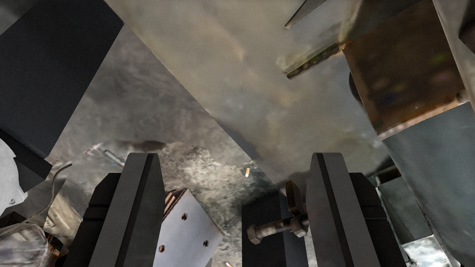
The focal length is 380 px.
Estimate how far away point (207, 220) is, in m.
1.259
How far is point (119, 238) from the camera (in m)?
0.077
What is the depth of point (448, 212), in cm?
37.9
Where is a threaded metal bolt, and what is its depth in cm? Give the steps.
Position in the image: (270, 229)
Endpoints: (248, 236), (290, 219)
Size in pixels = sqrt((290 - 248)**2 + (236 - 219)**2) = 45 px
Actual size ~ 6.3 cm
Distance from the camera = focal length * actual size / size in pixels = 380 * 6.3 / 45 = 53.2 cm
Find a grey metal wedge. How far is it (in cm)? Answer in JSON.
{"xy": [308, 6], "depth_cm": 37.1}
